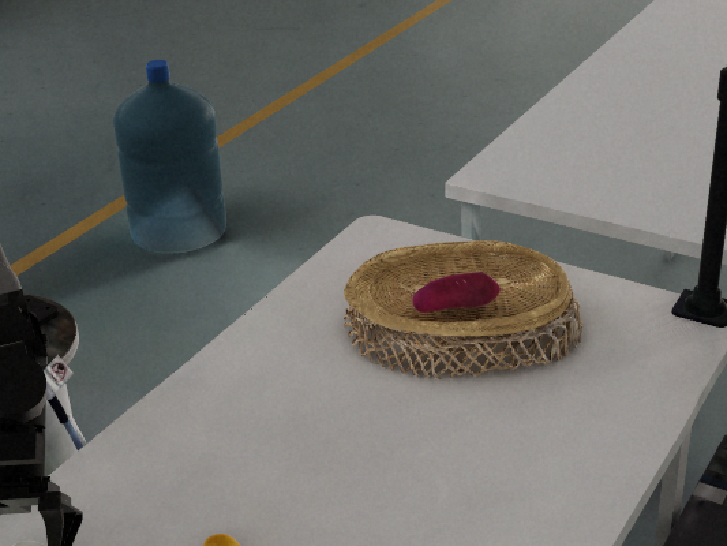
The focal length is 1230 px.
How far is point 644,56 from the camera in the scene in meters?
2.416

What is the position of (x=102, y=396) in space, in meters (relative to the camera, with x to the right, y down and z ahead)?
(-0.591, 0.280, 2.788)

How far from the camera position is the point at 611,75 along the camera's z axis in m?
2.342

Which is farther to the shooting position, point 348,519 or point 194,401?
point 194,401

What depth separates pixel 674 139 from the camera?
209.6 cm

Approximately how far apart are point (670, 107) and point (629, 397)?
2.858ft

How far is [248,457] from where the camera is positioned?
1.428 metres

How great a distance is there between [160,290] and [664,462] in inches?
77.63

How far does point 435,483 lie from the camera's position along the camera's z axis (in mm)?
1378

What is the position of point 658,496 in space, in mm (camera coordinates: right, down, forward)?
(582, 441, 2442)

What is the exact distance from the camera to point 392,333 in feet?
5.123

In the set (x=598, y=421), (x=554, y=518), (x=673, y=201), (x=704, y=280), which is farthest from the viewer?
(x=673, y=201)

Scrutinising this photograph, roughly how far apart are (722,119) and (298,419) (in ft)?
2.067

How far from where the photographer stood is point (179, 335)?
9.803 feet

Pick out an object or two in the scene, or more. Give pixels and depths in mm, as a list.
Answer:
- purple sweet potato (476,290): 1538 mm
- brown wicker basket (375,296): 1601 mm

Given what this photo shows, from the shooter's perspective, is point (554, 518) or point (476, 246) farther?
point (476, 246)

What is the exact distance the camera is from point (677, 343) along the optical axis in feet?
5.221

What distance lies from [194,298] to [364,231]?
133.6cm
